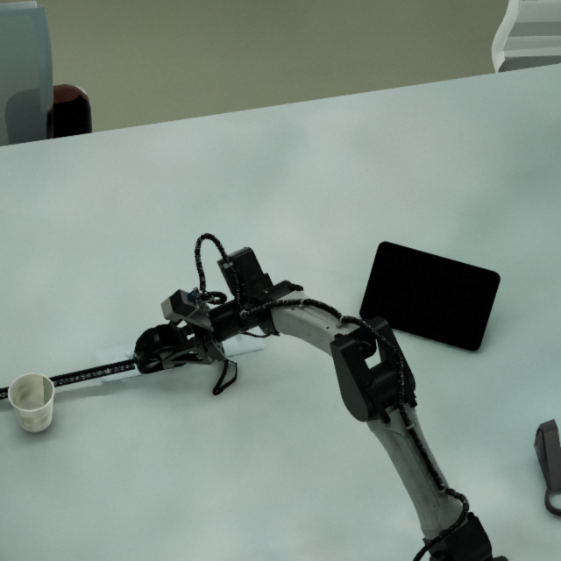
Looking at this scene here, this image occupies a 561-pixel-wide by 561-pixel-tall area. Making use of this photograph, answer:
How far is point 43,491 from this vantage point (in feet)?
6.007

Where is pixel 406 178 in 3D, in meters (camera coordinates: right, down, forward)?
(0.257, -0.209, 2.348)

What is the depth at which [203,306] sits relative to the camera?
1858 mm

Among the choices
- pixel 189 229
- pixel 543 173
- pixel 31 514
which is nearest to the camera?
pixel 31 514

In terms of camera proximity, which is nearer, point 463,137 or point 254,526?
point 254,526

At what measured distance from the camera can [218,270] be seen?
84.76 inches

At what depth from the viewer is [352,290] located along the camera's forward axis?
2146 mm

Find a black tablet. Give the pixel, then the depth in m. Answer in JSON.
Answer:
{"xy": [452, 302], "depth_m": 2.064}

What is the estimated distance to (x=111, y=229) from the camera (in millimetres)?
2199

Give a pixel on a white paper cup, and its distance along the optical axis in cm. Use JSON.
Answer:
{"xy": [38, 396], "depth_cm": 191.5}

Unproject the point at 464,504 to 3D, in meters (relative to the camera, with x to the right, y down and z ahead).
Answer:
(0.258, 0.314, 1.613)

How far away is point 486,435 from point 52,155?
3.356ft

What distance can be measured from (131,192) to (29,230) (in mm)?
216

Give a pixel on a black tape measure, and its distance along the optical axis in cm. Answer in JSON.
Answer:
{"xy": [149, 352], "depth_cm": 189.0}

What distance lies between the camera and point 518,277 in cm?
219.8

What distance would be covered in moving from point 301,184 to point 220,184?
0.162 m

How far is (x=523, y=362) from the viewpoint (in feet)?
6.786

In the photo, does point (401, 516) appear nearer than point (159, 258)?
Yes

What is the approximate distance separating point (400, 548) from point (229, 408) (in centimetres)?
37.3

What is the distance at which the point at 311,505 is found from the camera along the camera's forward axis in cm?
185.1
